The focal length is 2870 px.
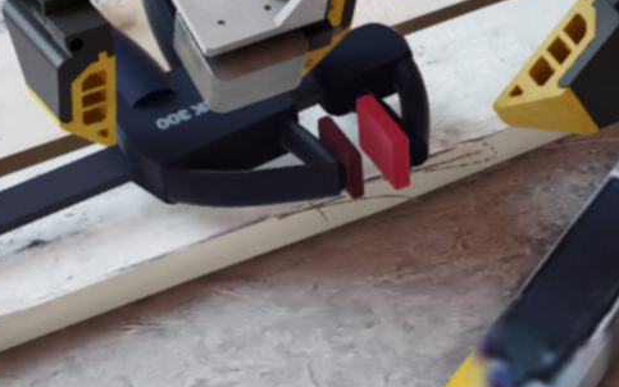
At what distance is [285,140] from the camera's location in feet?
4.020

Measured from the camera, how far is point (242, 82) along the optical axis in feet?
3.624

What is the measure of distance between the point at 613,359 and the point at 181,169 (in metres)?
0.196

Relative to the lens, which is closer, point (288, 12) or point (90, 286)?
point (288, 12)

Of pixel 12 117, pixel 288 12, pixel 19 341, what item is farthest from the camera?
pixel 12 117

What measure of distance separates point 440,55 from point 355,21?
0.045m

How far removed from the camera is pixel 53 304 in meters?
1.192

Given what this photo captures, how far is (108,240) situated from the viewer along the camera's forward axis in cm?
121.5

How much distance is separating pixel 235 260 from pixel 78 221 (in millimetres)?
69

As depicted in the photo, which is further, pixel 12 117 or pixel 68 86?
pixel 12 117

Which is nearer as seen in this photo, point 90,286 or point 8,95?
point 90,286

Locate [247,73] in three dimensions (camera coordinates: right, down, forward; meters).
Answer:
(-0.024, -0.046, 1.102)

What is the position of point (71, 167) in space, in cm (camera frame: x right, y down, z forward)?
(-10.1, -1.1, 121.9)

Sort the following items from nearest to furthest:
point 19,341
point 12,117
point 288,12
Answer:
point 288,12
point 19,341
point 12,117

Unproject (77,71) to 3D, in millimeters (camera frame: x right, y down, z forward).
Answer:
(-93, -49, 1151)

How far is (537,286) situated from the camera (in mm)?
1193

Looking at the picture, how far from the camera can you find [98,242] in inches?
47.78

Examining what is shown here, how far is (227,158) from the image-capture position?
1.219m

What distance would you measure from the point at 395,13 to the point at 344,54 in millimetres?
82

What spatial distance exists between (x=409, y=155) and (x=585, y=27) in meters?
0.096

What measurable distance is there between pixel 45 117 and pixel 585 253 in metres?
0.249

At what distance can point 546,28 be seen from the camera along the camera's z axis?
1314 millimetres

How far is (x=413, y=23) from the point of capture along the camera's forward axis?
1.322 metres
